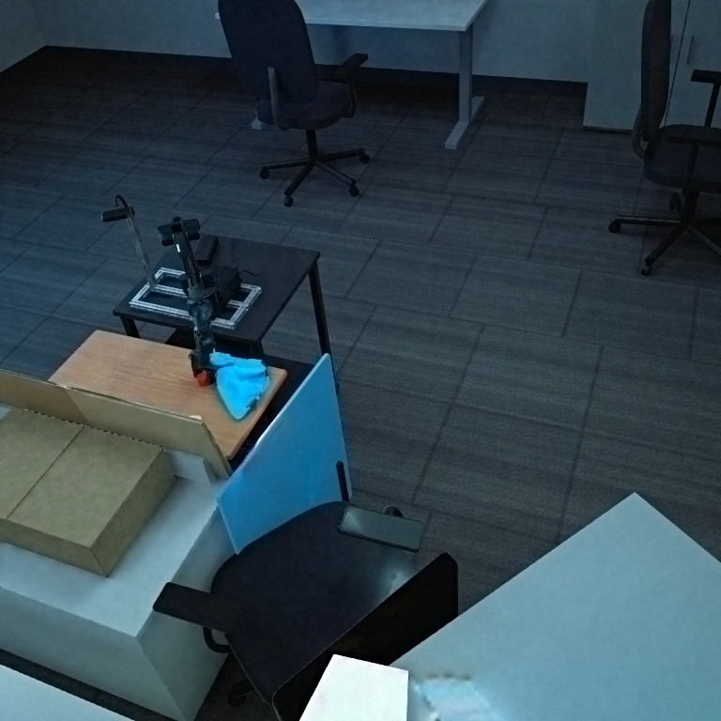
Farther one, the cardboard shipping box at (58,516) or the blue cloth at (246,380)?
=> blue cloth
distance camera the cardboard panel at (196,437)
[m] Leave out the unit.
=> 1.86
Answer this for the image: the spot at pixel (280,318) closer to the camera than the spot at pixel (667,508)?
=> No.
In terms of distance from the camera, does the spot at pixel (400,372) exceed the spot at pixel (169,319)?
=> Yes.
The cardboard shipping box at (58,516) is how far from the cardboard panel at (196,437) in m? Leave out the unit.
=> 0.37
depth check: the spot at pixel (264,270) vs the spot at pixel (472,389), which is farther
=> spot at pixel (472,389)
